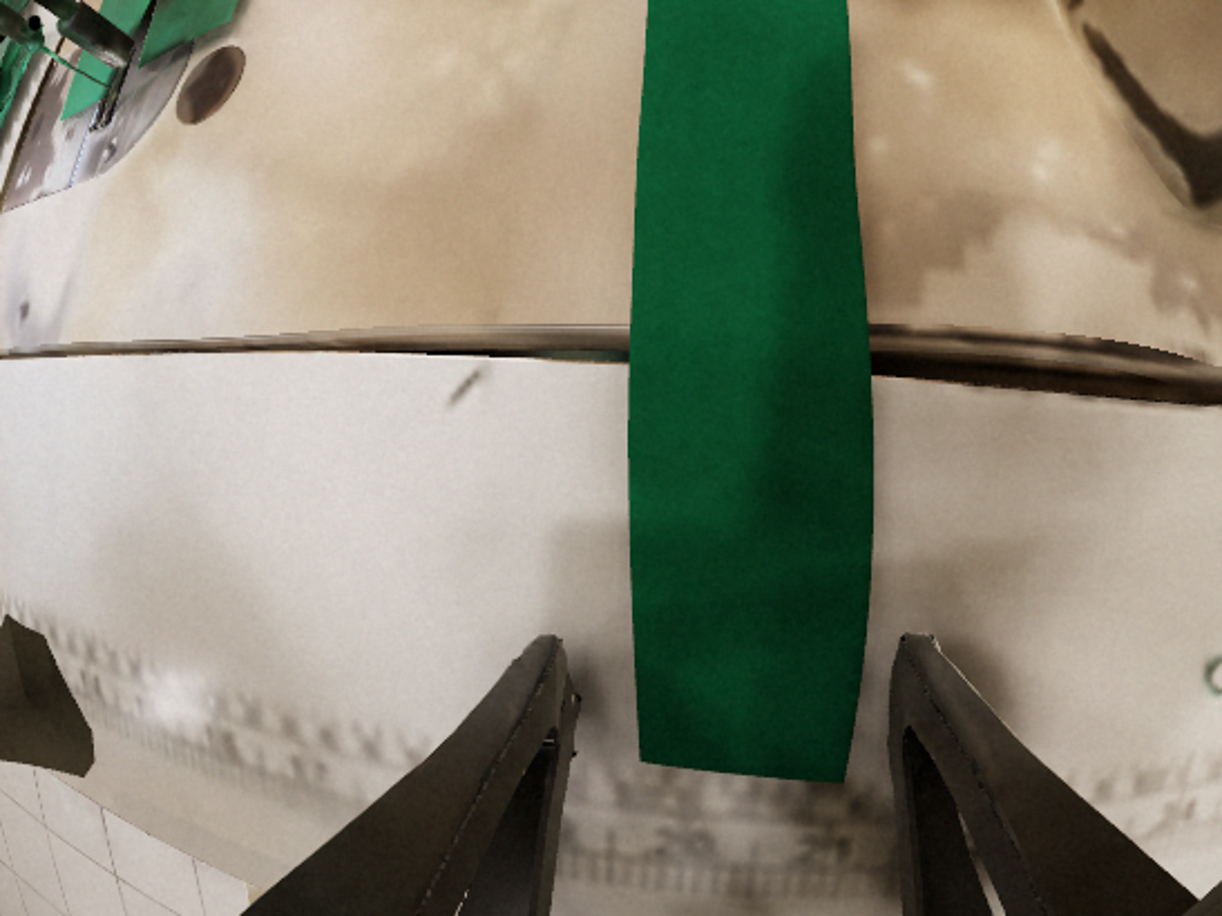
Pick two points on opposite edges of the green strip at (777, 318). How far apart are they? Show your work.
Physical span ≈ 3.9 cm
Edges: (629, 318), (866, 318)
Span in pixels = 866 - 629 = 237 px
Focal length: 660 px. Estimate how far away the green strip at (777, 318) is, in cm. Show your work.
Distance = focal length * physical span / span in pixels = 660 * 3.9 / 237 = 10.9 cm
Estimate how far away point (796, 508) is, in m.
0.10
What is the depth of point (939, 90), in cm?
11.1
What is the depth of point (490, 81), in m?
0.12
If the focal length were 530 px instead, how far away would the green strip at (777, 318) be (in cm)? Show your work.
Distance = focal length * physical span / span in pixels = 530 * 3.9 / 237 = 8.7 cm
